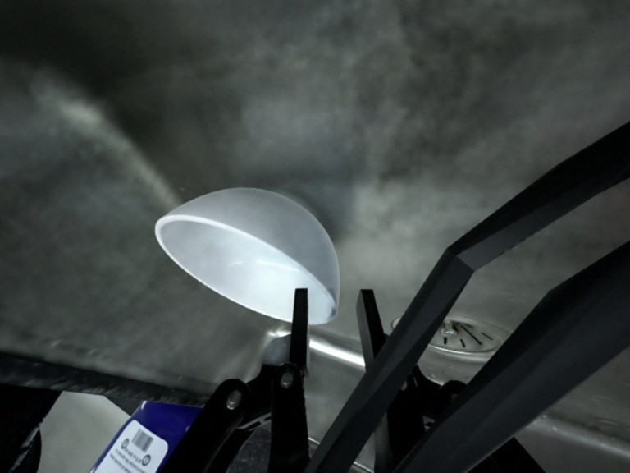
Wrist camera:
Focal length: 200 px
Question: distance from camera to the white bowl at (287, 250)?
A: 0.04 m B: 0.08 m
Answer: B

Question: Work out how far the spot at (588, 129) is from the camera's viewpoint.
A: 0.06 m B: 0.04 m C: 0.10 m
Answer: A

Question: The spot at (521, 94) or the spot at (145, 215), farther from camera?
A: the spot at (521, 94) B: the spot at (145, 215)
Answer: B

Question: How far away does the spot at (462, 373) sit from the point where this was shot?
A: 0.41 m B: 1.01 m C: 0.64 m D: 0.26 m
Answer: D

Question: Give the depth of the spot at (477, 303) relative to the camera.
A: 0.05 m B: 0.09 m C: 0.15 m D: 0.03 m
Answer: C

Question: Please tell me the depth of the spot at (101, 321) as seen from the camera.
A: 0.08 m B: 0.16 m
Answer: B

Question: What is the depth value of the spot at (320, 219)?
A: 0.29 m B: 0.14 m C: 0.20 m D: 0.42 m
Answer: B

